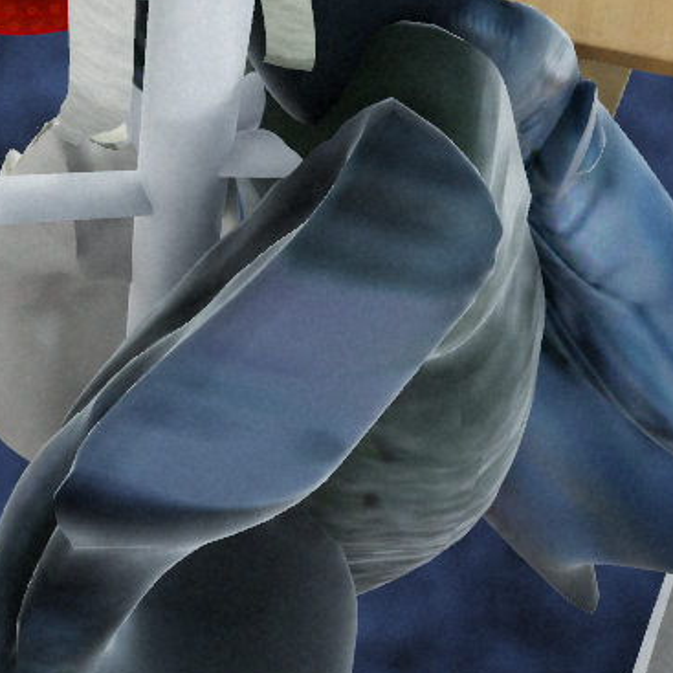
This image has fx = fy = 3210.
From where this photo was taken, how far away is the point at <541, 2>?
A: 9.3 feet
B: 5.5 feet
B
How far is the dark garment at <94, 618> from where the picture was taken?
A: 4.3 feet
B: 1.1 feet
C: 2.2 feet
A
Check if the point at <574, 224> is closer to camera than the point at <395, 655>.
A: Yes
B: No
A
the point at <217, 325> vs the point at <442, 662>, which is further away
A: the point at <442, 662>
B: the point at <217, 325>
A
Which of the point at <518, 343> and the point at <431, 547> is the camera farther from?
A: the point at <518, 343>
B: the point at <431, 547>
B
